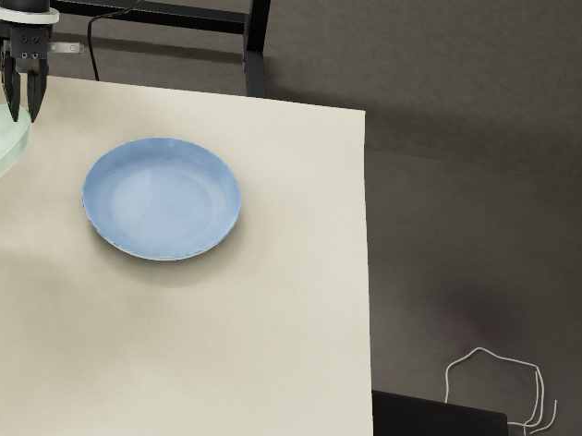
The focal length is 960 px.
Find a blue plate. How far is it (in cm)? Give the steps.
Location: (119, 197)
Opposite edges: (82, 198), (240, 198)
Size in pixels = 240 − 82 = 158 px
Actual size ≈ 19.1 cm
Distance = focal length × actual size / size in pixels = 960 × 19.1 / 158 = 116.1 cm
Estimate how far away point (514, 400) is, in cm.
206.0
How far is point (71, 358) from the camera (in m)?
1.051
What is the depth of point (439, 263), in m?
2.242
